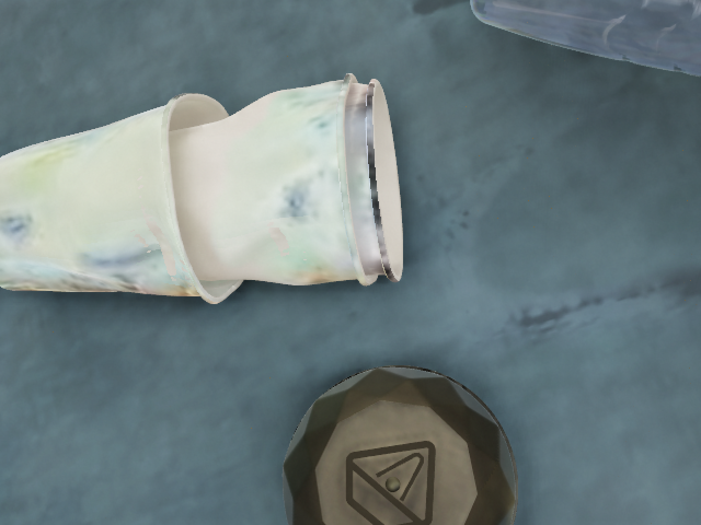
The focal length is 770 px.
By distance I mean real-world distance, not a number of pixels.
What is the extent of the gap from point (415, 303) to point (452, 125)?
0.08 metres

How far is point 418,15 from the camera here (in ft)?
1.13

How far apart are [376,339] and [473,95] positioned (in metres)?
0.11

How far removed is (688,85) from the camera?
0.32 metres

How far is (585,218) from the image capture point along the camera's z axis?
1.018 feet

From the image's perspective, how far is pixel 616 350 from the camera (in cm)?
29.4

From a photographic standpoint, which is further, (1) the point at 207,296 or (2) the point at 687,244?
(2) the point at 687,244

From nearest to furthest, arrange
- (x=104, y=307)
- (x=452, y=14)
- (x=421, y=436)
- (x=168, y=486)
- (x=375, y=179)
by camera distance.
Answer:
(x=421, y=436) → (x=375, y=179) → (x=168, y=486) → (x=104, y=307) → (x=452, y=14)

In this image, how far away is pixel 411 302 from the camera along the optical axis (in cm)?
30.6

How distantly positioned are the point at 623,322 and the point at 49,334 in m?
0.23

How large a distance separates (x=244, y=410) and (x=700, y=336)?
17.6cm

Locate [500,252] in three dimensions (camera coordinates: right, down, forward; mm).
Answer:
(60, -4, 309)

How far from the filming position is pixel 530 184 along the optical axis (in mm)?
316

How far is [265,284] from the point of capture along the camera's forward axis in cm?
31.4

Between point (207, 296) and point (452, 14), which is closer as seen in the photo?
point (207, 296)

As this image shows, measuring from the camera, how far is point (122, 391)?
306 mm

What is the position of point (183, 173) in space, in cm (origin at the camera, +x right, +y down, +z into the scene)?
(-5.6, -3.0, 26.1)
